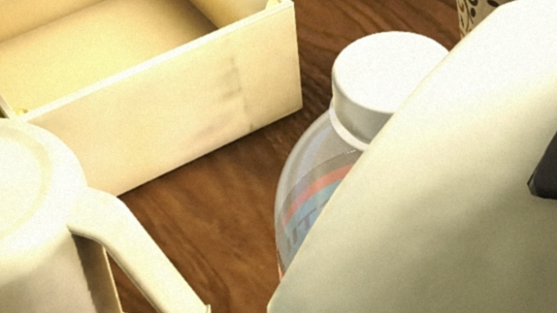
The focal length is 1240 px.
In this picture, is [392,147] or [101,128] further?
[101,128]

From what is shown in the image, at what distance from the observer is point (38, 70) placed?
0.600 metres

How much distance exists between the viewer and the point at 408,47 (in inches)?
11.33

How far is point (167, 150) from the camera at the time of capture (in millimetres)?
539

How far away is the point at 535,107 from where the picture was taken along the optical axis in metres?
0.145

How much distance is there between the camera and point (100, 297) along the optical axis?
430 millimetres

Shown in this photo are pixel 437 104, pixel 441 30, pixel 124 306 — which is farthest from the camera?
pixel 441 30

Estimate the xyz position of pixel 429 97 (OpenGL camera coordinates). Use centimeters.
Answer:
(1.9, 0.7, -15.5)

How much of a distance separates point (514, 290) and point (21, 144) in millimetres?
318

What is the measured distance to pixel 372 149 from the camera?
5.97 inches

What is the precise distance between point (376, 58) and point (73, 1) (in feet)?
1.207

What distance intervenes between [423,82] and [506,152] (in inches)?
0.94

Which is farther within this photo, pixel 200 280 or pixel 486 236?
pixel 200 280

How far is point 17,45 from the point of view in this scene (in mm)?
616

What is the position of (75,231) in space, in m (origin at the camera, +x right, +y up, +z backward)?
(-0.065, -0.024, -0.399)

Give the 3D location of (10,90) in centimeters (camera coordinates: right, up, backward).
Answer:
(-12.8, 3.1, -59.0)

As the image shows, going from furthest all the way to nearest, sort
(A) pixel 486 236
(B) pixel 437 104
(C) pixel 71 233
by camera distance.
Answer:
(C) pixel 71 233 → (B) pixel 437 104 → (A) pixel 486 236

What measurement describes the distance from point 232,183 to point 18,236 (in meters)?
0.164

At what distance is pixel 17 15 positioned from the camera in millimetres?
614

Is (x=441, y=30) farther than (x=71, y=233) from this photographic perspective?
Yes

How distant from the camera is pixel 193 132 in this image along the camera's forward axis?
54.1cm

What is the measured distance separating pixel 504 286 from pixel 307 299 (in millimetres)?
22

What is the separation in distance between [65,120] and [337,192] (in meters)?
0.362
